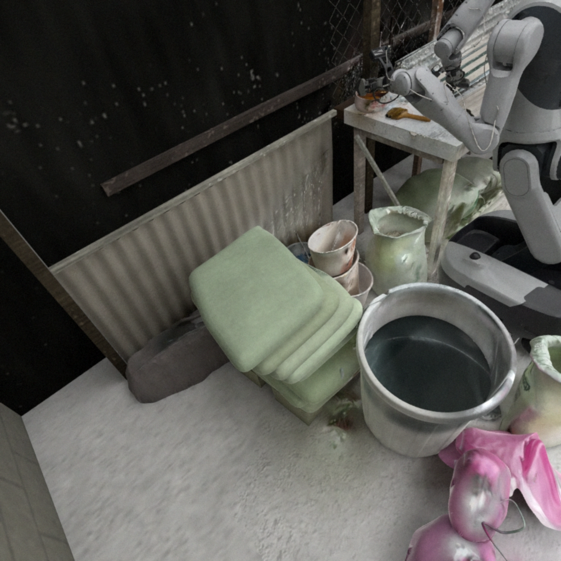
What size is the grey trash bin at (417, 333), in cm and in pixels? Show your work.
Actual size ≈ 59.5 cm
Opposite edges: (363, 410), (489, 309)
Size in pixels = √((489 - 363)² + (410 - 309)²) = 161 px
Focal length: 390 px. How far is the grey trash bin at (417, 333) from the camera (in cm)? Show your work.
Depth = focal length · actual size / size in pixels = 390 · 59.5 / 161 = 144.1 cm
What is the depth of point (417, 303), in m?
1.539
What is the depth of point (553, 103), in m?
1.345
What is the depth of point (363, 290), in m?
2.207
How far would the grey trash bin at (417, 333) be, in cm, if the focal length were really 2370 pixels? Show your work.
Depth = focal length · actual size / size in pixels = 2370 · 59.5 / 161 = 875.9 cm
